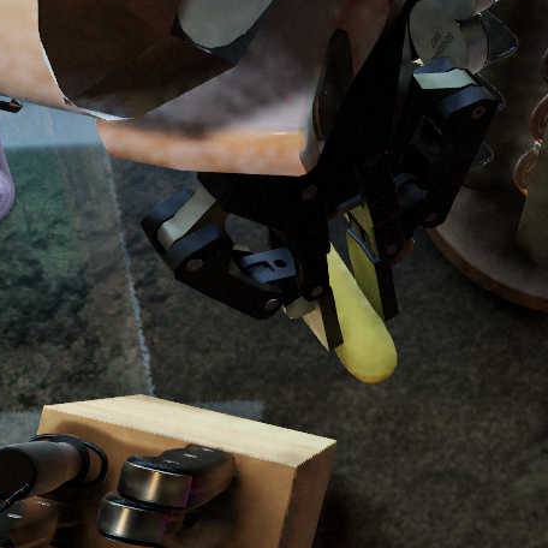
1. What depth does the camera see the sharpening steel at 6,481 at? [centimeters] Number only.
62.2
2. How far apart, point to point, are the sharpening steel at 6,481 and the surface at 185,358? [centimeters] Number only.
36.7
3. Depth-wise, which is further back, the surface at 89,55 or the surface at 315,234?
surface at 315,234
